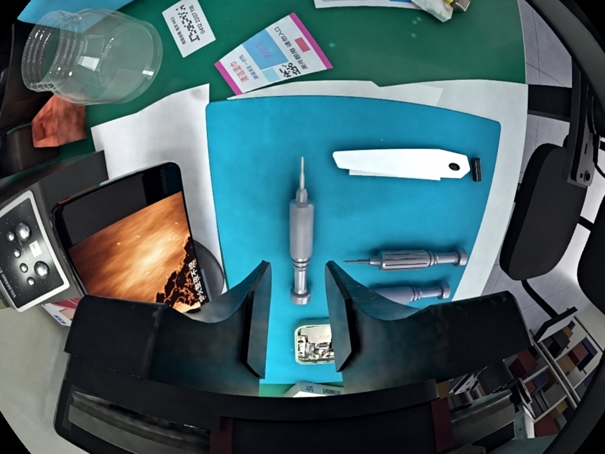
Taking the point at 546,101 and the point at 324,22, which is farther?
the point at 546,101

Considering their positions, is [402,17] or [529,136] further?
[529,136]

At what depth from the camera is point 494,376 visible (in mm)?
275

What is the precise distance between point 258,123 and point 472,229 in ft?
0.65

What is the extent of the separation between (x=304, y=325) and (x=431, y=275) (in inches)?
5.04

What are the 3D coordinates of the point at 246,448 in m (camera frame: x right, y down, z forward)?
(-0.007, 0.027, 0.020)

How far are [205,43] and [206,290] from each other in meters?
0.17

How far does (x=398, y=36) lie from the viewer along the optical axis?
4.68 inches

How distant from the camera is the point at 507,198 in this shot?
17.4cm

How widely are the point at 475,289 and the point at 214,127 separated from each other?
0.979 feet

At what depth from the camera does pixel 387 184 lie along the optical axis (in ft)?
0.54

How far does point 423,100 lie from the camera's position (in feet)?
0.45

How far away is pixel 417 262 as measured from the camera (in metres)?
0.18

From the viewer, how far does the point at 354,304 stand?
3.13 inches

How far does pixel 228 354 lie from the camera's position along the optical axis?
0.200 feet

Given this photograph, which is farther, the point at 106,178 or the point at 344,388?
the point at 106,178

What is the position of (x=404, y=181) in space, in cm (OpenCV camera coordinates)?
(7.3, -3.3, 16.3)
